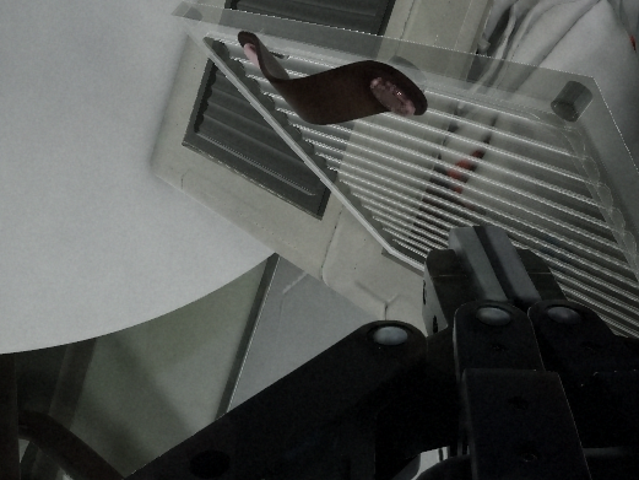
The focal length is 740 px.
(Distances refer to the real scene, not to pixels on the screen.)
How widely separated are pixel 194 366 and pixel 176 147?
593 millimetres

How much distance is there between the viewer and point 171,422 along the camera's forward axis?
3.888 feet

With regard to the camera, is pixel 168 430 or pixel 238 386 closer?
pixel 238 386

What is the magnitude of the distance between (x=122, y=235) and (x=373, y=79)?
512 mm

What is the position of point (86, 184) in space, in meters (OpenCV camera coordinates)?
(-0.204, -0.048, 0.642)

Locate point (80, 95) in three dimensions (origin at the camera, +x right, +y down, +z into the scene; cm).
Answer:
(-20.0, -12.1, 61.3)

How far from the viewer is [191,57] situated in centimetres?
63.7

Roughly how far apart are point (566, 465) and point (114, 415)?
4.411 feet

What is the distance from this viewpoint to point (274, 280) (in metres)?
1.011

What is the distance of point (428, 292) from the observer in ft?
0.495

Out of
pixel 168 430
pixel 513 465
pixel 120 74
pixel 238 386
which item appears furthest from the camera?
pixel 168 430

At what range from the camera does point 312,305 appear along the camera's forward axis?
3.097ft

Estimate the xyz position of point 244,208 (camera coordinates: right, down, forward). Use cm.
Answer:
(-5.5, -2.4, 54.6)

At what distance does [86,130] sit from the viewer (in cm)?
62.6

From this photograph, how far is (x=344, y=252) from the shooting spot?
45.6 centimetres

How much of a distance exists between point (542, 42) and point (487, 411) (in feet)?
1.237

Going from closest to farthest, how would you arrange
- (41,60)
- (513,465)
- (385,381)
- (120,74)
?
(513,465) → (385,381) → (41,60) → (120,74)

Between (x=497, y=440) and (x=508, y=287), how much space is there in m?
0.052

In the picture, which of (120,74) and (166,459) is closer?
(166,459)

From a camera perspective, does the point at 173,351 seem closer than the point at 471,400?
No

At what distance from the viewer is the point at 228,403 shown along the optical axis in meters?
1.047

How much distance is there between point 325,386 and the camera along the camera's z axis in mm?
105

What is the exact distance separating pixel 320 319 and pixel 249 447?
2.748ft
